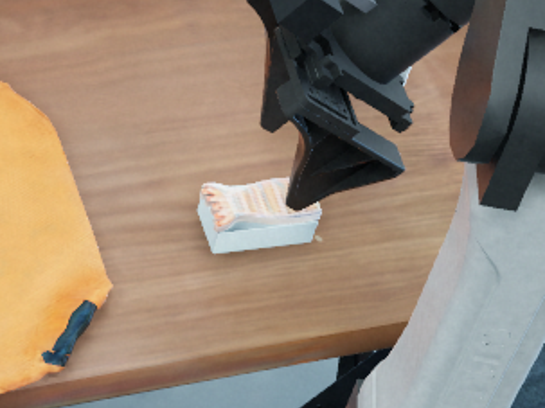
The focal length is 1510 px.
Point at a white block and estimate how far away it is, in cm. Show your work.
Pixel: (247, 227)
Edges: (201, 219), (319, 210)
Size in pixels = sqrt((319 - 201)^2 + (219 - 210)^2) = 118 px
Real size ≈ 7.4 cm
Distance = focal length * real size / size in pixels = 1510 * 7.4 / 118 = 94.7 cm
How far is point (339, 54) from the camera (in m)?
0.842
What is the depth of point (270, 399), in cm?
170.6
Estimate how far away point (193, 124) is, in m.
1.026
